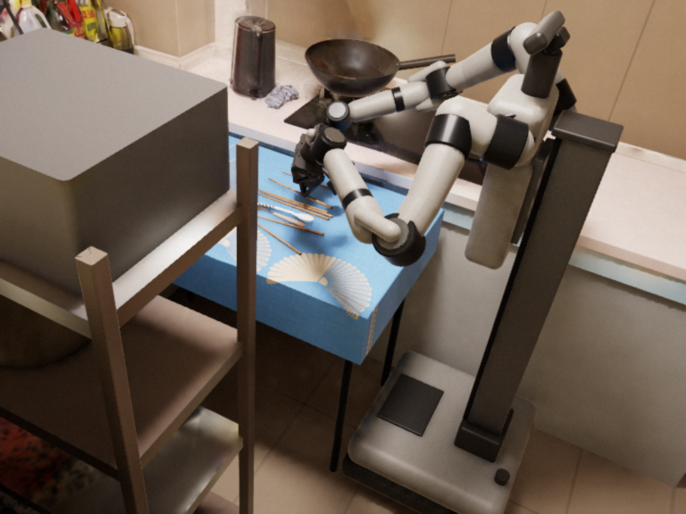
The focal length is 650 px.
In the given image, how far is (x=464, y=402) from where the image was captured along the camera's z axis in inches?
80.85

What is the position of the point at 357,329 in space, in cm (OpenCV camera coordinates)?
(3.5, 17.2, 153.7)

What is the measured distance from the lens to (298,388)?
2.290 metres

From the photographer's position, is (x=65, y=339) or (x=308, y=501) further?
(x=308, y=501)

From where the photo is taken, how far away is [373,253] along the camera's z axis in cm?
169.1

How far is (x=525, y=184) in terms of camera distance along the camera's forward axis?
4.501 ft

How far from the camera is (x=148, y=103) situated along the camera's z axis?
0.939m

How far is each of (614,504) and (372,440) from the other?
817 mm

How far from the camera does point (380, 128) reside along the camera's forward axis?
2128 mm

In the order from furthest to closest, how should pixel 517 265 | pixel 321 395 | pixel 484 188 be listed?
pixel 321 395, pixel 517 265, pixel 484 188

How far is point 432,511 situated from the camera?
6.102 feet

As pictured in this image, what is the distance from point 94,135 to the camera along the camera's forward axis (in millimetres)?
855

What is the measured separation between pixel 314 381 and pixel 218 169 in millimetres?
1392

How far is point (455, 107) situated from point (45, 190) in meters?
0.744

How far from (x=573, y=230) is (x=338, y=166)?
0.531 metres

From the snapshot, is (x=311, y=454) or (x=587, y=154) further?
(x=311, y=454)

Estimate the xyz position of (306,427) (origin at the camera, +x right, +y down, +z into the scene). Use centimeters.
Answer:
(-12.1, 57.0, 216.3)
